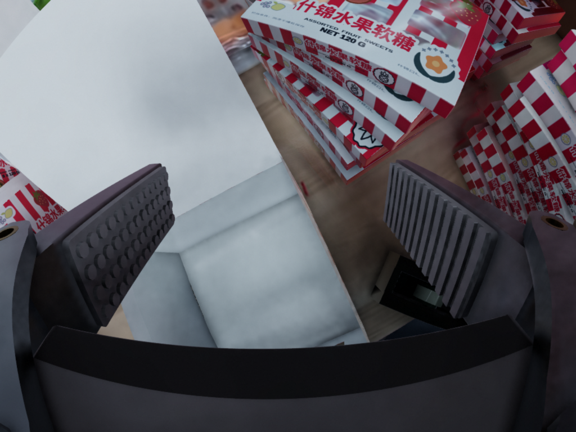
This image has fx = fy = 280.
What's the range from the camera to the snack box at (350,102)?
0.236 m.
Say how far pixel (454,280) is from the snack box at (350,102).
0.219 m.
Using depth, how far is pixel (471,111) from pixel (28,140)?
0.558 m.
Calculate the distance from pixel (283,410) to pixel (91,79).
0.219 m.
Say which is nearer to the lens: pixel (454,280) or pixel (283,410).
Pixel (283,410).
